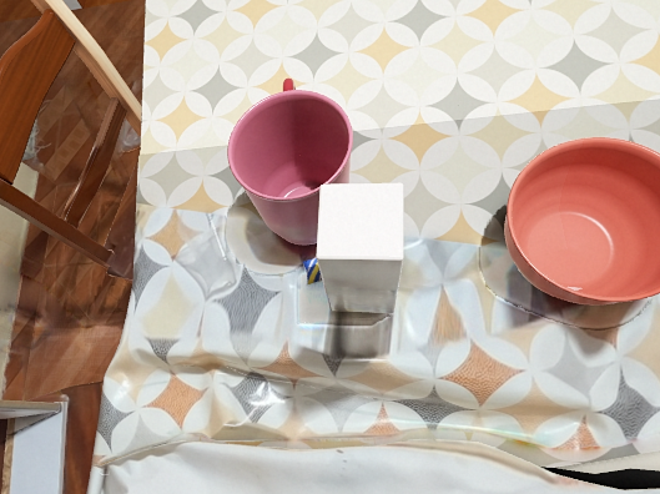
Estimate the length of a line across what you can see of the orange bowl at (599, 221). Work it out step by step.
Physical size ≈ 17.4 cm
Opposite edges: (591, 137), (591, 305)
Size in the image = 305 − 137 = 168 px
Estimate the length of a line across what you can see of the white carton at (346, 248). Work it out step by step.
Physical size ≈ 7.2 cm
Opposite edges: (316, 248), (402, 248)
Size in the image = 402 − 316 = 86 px
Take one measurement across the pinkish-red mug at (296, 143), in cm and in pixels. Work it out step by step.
Physical size ≈ 13.4 cm
Opposite edges: (259, 213), (323, 94)
Size in the image = √((323 − 259)² + (213 − 94)²) = 135 px
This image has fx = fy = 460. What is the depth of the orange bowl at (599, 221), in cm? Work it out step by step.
Depth = focal length × physical size ÷ size in the image = 460 × 17.4 ÷ 168 = 47.6 cm
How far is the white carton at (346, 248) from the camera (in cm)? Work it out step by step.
Depth = focal length × physical size ÷ size in the image = 460 × 7.2 ÷ 86 = 38.5 cm
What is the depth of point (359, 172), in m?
0.60
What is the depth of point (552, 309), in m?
0.49
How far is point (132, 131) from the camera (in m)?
1.66
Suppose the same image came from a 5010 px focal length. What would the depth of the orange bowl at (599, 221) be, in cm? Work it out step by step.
Depth = focal length × physical size ÷ size in the image = 5010 × 17.4 ÷ 168 = 518.9 cm
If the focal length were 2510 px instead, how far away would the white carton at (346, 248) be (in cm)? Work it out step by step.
Depth = focal length × physical size ÷ size in the image = 2510 × 7.2 ÷ 86 = 210.1 cm
